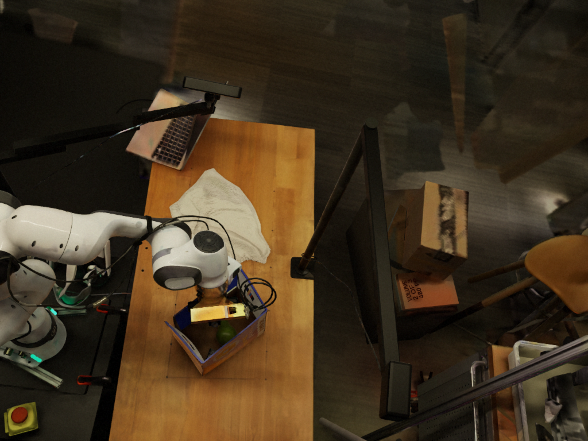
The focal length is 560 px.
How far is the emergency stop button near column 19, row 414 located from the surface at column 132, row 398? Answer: 0.31 metres
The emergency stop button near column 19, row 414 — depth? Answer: 1.60 metres
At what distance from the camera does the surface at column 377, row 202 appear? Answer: 1.11 metres
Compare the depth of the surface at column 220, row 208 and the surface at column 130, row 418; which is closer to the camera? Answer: the surface at column 130, row 418
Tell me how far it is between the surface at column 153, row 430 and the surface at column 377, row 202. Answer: 1.02 metres
